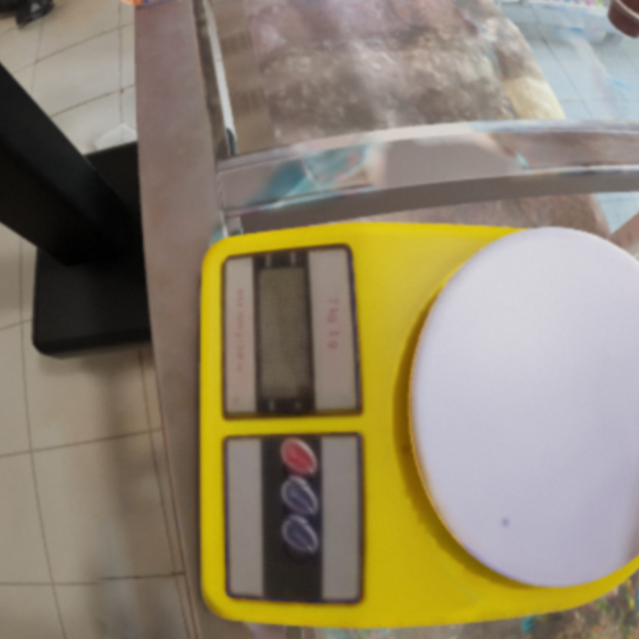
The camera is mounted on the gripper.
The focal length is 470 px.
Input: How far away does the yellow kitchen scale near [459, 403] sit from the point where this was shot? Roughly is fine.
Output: Estimated at 6 inches.
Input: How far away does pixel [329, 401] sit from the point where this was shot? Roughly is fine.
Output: Estimated at 7 inches.
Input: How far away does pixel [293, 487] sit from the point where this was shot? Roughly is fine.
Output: Estimated at 7 inches.
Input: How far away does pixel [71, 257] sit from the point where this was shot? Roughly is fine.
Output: Estimated at 40 inches.
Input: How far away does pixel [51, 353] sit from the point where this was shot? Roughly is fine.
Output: Estimated at 41 inches.
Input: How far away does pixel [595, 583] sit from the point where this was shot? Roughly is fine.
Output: Estimated at 6 inches.
